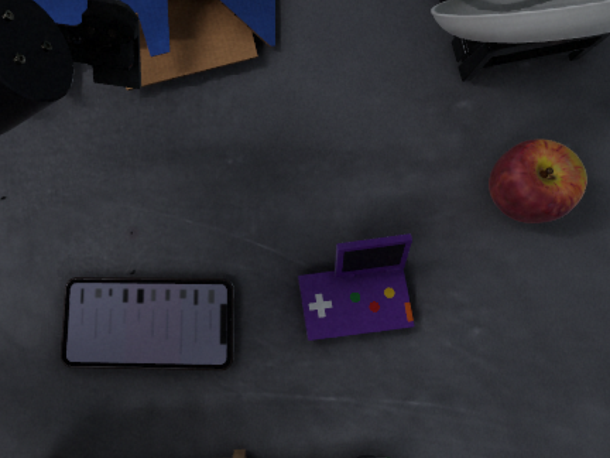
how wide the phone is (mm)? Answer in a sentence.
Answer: The phone measures 80 mm across.
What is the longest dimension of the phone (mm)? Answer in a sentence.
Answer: The length of the phone is about 156 mm.
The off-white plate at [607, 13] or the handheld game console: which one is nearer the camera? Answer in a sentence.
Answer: In this photo, of the off-white plate at [607, 13] and the handheld game console, the one closer to the camera is the off-white plate.
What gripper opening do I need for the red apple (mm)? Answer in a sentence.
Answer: The true width of the red apple is 75 mm.
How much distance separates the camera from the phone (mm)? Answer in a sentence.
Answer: The range from the camera to the phone is 551 mm.
